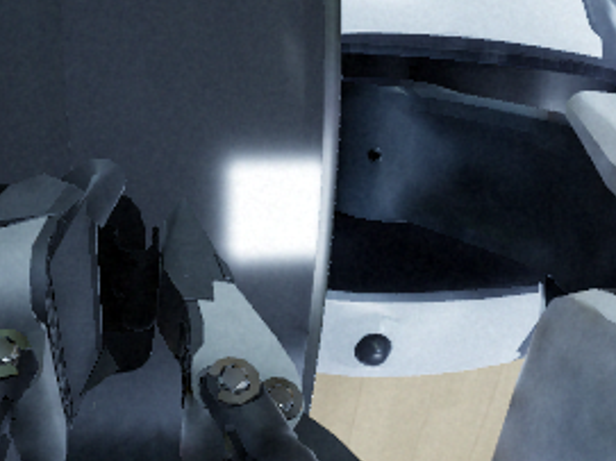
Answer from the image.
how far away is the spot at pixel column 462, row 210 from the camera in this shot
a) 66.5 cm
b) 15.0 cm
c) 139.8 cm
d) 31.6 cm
a
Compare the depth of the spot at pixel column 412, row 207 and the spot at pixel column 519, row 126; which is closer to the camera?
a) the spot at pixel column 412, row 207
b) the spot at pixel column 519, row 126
b
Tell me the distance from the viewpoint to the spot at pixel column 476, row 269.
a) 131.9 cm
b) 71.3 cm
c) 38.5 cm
b
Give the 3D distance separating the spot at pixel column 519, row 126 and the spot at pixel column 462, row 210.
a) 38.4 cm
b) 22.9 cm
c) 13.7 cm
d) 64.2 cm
c
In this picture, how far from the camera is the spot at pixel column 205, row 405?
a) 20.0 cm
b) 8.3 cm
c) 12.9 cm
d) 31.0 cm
b
